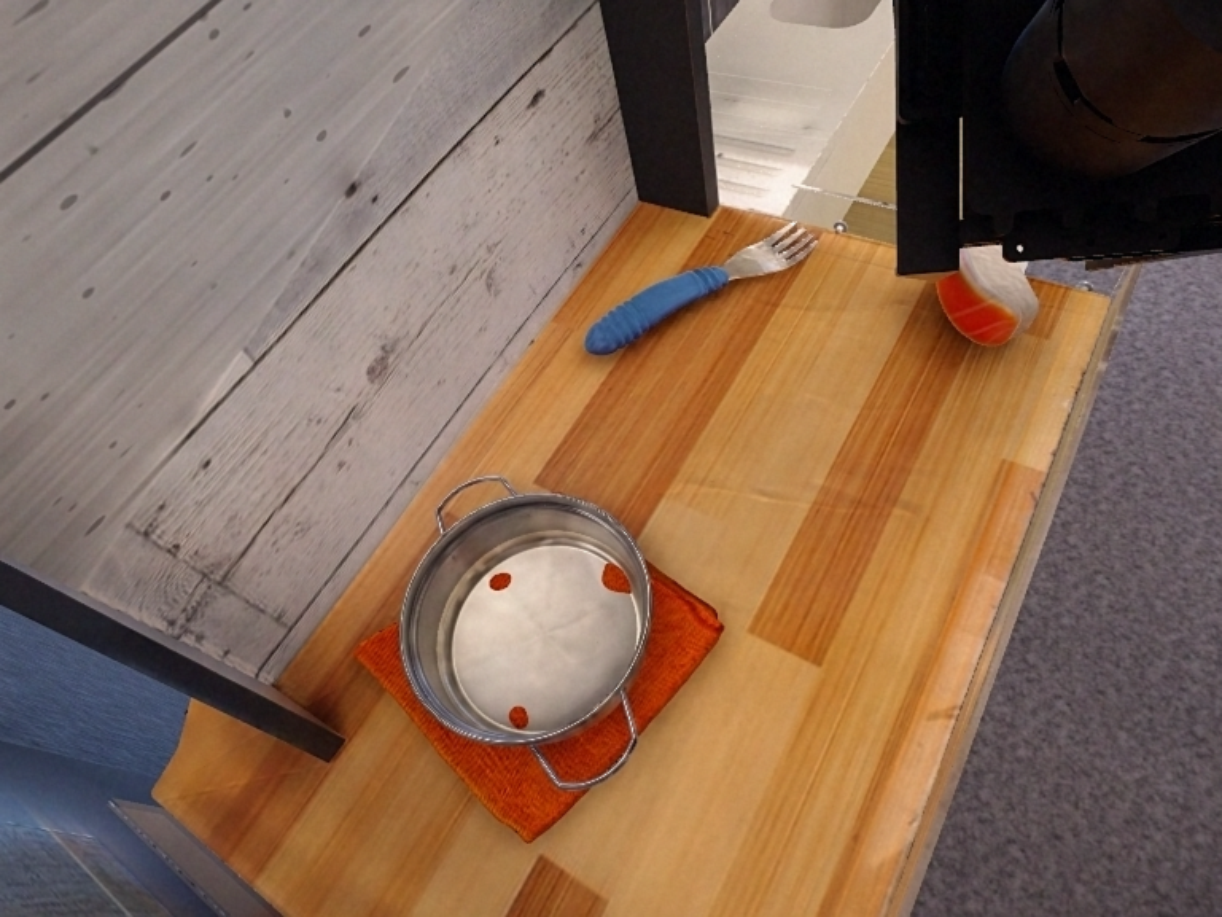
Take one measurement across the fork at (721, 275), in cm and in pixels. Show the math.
Real span ≈ 12.9 cm
Opposite edges: (583, 342), (797, 239)
Span in pixels = √((797 - 583)² + (342 - 239)²) = 237 px
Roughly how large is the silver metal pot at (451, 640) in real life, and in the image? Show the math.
Real span ≈ 9.9 cm
Opposite edges: (499, 746), (569, 496)
Span in pixels = √((569 - 499)² + (746 - 496)²) = 260 px
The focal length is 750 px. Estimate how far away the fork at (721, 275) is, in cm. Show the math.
Distance = focal length × real span / span in pixels = 750 × 12.9 / 237 = 40.8 cm
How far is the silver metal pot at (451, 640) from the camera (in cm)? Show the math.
Distance = focal length × real span / span in pixels = 750 × 9.9 / 260 = 28.6 cm
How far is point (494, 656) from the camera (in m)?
0.30
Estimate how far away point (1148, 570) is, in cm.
85.6
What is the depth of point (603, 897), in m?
0.26
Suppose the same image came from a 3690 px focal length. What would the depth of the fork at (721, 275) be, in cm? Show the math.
Distance = focal length × real span / span in pixels = 3690 × 12.9 / 237 = 200.8 cm
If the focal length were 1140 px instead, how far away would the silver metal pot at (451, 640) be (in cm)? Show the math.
Distance = focal length × real span / span in pixels = 1140 × 9.9 / 260 = 43.4 cm
